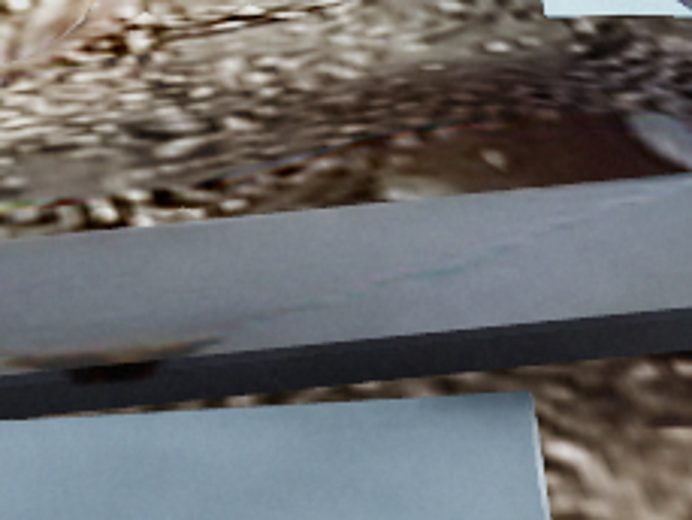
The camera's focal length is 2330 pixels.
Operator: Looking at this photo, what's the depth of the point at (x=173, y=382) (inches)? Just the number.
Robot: 7.8
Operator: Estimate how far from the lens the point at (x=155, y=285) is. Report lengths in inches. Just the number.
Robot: 8.3
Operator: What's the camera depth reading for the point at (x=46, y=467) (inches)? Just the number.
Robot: 7.3
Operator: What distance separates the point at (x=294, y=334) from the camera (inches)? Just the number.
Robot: 7.9
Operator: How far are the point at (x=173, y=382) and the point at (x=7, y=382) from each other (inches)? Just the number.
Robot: 0.6
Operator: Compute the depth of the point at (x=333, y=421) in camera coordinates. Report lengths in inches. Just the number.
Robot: 7.7
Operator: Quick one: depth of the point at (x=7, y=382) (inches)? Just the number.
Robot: 7.7
